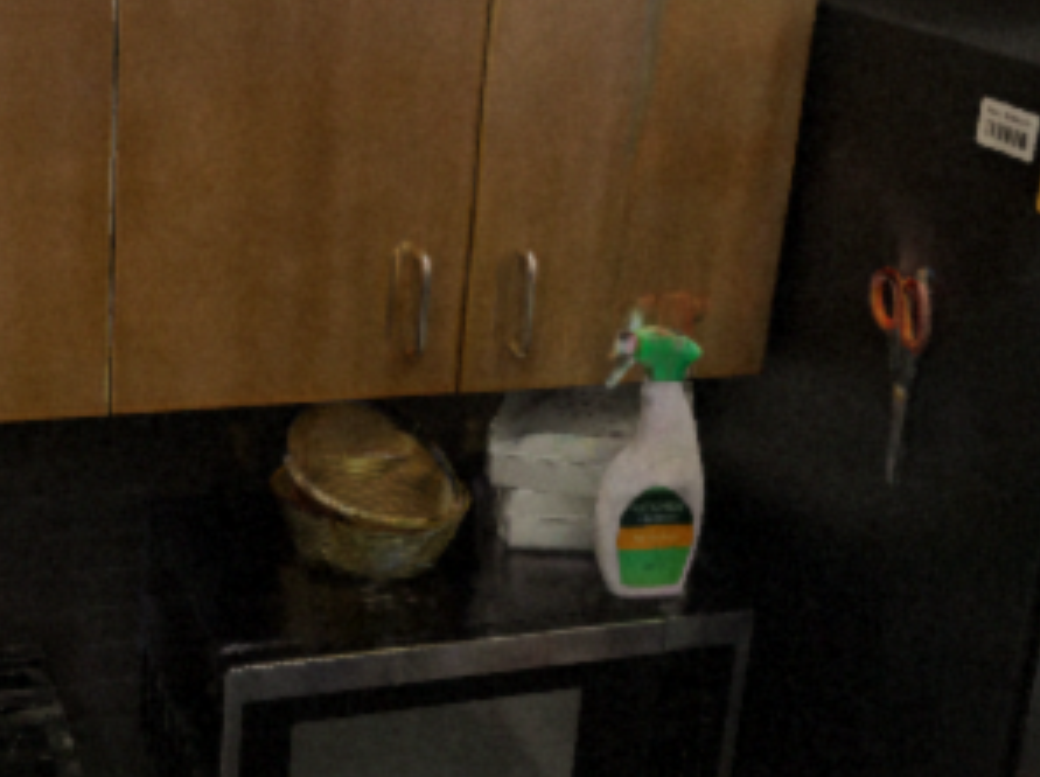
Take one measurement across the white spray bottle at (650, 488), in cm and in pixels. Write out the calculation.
Actual size ~ 27.4 cm
Edge pixels: (640, 597), (666, 329)
Size in pixels = sqrt((666 - 640)**2 + (597 - 329)**2) = 269 px
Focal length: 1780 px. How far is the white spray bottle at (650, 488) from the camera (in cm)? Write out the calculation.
Distance from the camera = focal length * actual size / size in pixels = 1780 * 27.4 / 269 = 181.3 cm
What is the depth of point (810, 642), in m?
1.826
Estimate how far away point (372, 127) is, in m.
1.618
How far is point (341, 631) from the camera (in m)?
1.665
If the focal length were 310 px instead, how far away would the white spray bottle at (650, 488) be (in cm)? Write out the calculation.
Distance from the camera = focal length * actual size / size in pixels = 310 * 27.4 / 269 = 31.6 cm
